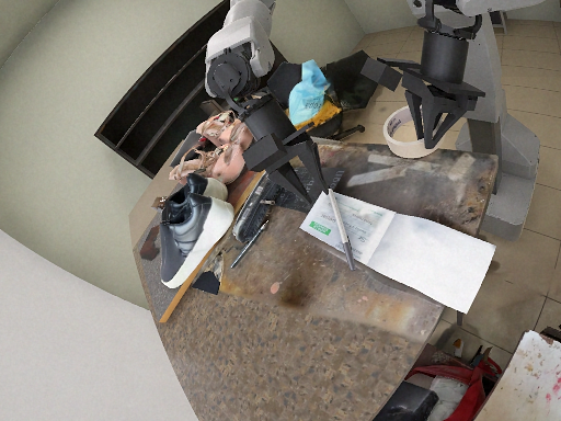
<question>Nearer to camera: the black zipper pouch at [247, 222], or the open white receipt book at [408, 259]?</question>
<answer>The open white receipt book</answer>
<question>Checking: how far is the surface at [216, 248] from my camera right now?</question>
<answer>26.1 inches</answer>
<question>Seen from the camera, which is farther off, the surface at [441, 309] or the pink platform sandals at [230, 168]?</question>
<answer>The pink platform sandals at [230, 168]</answer>
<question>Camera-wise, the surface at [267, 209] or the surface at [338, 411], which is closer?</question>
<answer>The surface at [338, 411]</answer>
